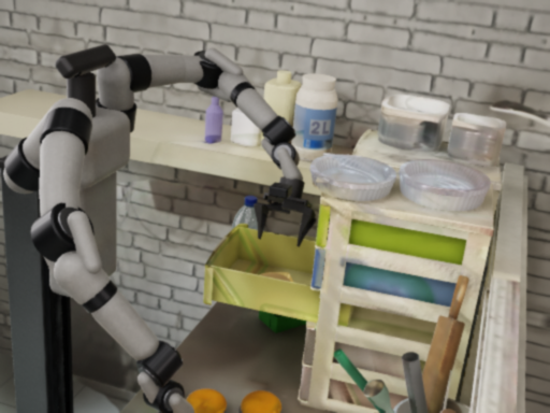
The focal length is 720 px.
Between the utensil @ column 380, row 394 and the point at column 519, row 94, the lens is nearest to the utensil @ column 380, row 394.
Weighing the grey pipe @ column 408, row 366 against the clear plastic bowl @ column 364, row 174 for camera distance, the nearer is the grey pipe.
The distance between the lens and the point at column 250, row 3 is 2.12 m.
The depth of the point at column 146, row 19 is 2.25 m.
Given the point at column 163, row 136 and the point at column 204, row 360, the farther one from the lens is the point at column 163, row 136.
